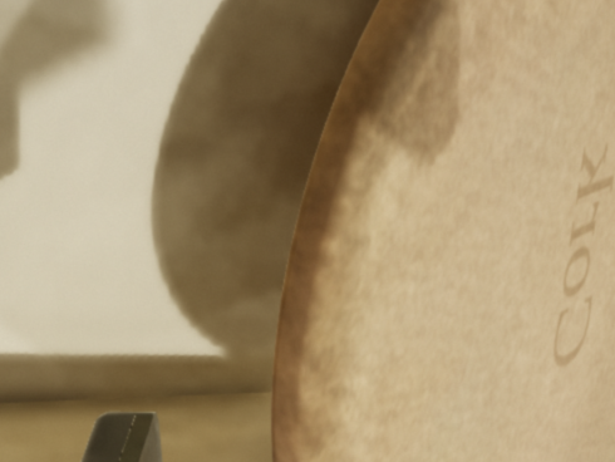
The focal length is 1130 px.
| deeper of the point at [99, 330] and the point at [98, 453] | The point at [99, 330] |
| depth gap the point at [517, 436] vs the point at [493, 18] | 5.2 centimetres |
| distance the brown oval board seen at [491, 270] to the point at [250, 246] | 5.8 centimetres |
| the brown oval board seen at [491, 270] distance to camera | 21.0 centimetres |
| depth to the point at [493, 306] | 21.5 centimetres |
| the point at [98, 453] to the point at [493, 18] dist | 9.8 centimetres |
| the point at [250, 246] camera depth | 24.4 centimetres |
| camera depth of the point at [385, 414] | 19.4 centimetres |
